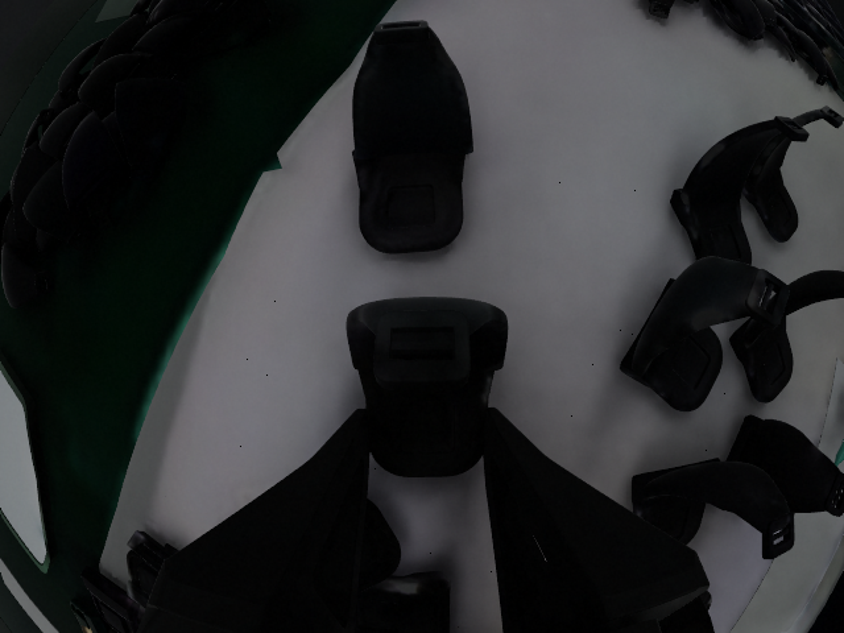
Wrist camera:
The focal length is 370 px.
What depth does the camera see the black cover @ (147, 102) at? Report lengths in centimeters. Tell me briefly.
Approximately 12.6 centimeters.

The black cover @ (147, 102), relative to the gripper: left side or right side? Tell me briefly.
Should be left.

Please report the up or down distance, in the wrist camera image, between the gripper's pointing line and the black cover @ (147, 102). Report lengths in centimeters. Tell me briefly.
Around 11.6 centimeters up, I think.

